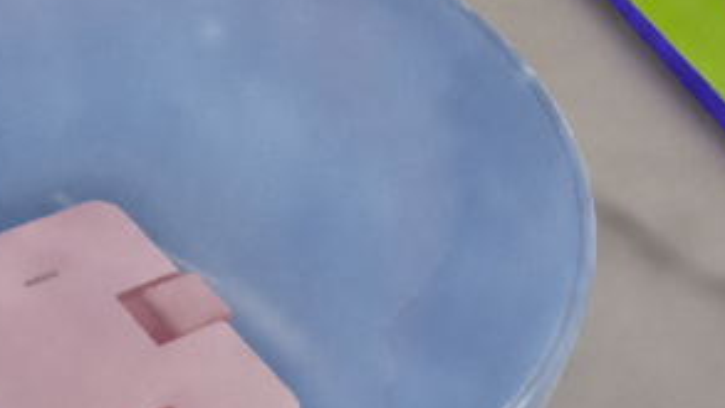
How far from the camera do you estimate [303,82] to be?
0.316 m

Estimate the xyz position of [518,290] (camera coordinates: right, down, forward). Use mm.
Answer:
(25, 14, 277)

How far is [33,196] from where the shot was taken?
0.323 metres

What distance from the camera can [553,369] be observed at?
0.230 metres

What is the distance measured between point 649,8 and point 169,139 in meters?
0.145

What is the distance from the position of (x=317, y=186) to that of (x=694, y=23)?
13.6 centimetres

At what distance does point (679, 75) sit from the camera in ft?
1.337

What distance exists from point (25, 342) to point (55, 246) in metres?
0.025

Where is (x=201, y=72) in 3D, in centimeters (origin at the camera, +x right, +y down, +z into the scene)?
(-3.1, -2.5, 32.1)

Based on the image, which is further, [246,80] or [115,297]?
[246,80]

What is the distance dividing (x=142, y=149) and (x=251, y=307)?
0.038 m

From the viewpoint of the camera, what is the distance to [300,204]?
321 millimetres

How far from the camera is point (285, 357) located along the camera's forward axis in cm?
31.5

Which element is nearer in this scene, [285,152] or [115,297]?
[115,297]

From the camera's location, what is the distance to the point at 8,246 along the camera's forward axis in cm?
29.5

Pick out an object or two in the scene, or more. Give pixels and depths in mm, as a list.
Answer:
- pink rounded block (3, 325): 280 mm

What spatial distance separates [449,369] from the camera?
0.952 feet
